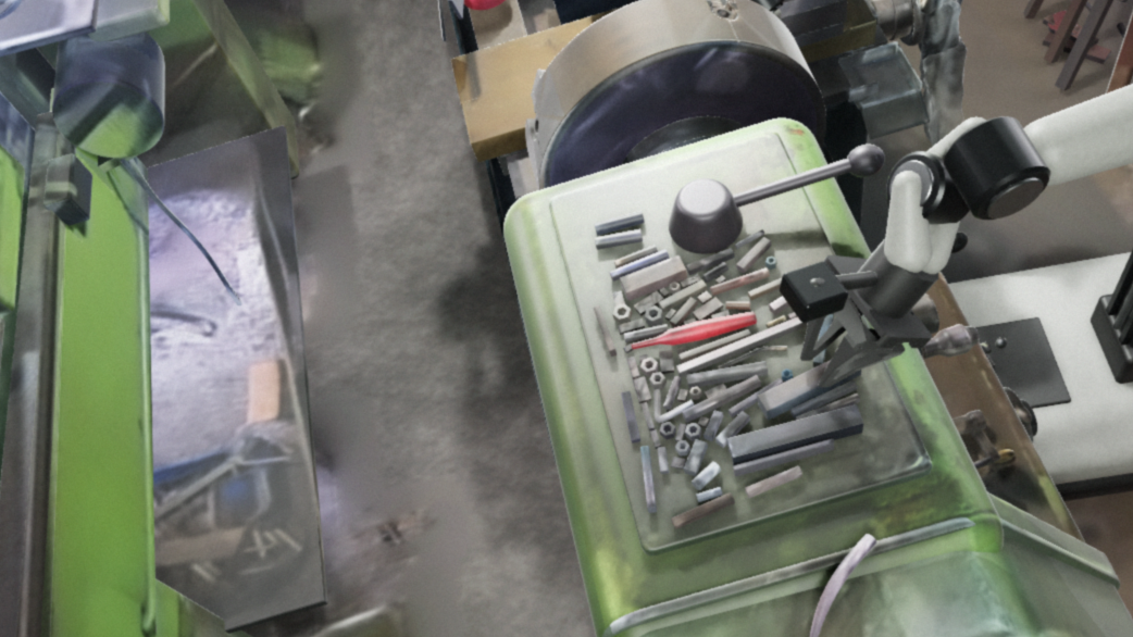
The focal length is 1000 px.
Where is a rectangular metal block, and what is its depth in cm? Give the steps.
Location: (670, 267)
Edges: (623, 290), (683, 266)
Span in pixels = √((683 − 623)² + (290 − 266)²) = 65 px
True span ≈ 6.8 cm
Depth = focal length × true span ÷ span in pixels = 1000 × 6.8 ÷ 65 = 104.6 cm
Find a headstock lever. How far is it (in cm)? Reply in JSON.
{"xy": [712, 213], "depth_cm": 103.3}
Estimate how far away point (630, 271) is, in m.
1.063
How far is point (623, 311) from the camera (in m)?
1.044
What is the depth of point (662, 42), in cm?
118.8
